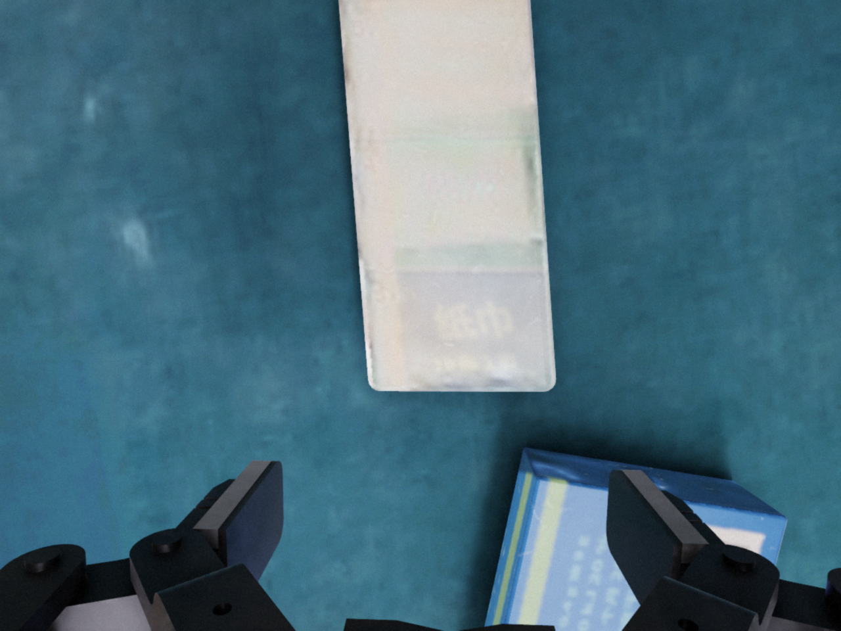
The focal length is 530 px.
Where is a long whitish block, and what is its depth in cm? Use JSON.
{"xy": [412, 215], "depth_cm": 21.5}
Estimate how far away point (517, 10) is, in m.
0.21
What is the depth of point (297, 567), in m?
0.27
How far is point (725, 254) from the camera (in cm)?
25.1
